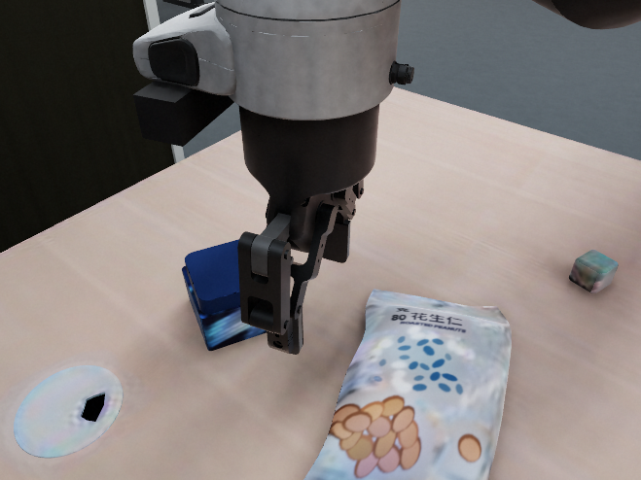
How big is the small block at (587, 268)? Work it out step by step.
Actual span ≈ 3.7 cm
Endpoints: (574, 261), (611, 281)
Span in pixels = √((611 - 574)² + (281 - 261)²) = 42 px
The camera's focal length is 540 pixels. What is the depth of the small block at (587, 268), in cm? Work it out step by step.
Depth = focal length × actual span / span in pixels = 540 × 3.7 / 42 = 47.6 cm
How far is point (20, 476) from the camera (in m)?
0.330
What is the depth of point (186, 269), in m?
0.429
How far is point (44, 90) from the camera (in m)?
0.990
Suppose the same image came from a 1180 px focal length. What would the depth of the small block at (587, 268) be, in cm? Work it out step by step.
Depth = focal length × actual span / span in pixels = 1180 × 3.7 / 42 = 104.0 cm
